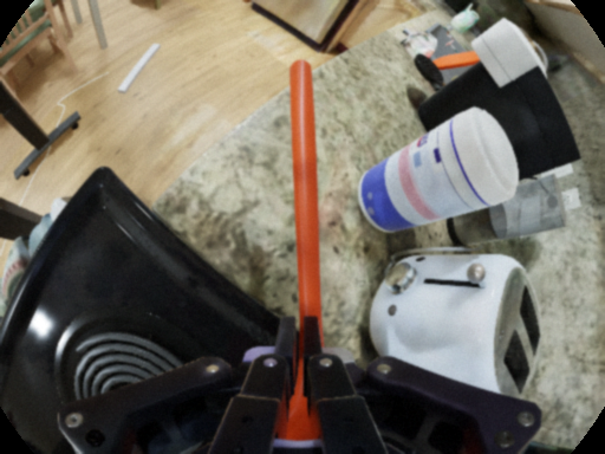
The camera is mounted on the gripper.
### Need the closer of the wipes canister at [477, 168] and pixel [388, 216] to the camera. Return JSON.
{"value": "wipes canister at [477, 168]"}

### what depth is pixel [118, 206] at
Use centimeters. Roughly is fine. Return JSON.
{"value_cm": 18}

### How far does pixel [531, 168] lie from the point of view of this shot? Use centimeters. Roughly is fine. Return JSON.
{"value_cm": 29}

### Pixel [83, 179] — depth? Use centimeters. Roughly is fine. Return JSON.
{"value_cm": 85}

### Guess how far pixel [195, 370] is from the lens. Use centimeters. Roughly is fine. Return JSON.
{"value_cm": 6}

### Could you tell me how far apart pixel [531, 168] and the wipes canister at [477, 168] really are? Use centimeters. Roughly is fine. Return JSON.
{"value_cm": 28}

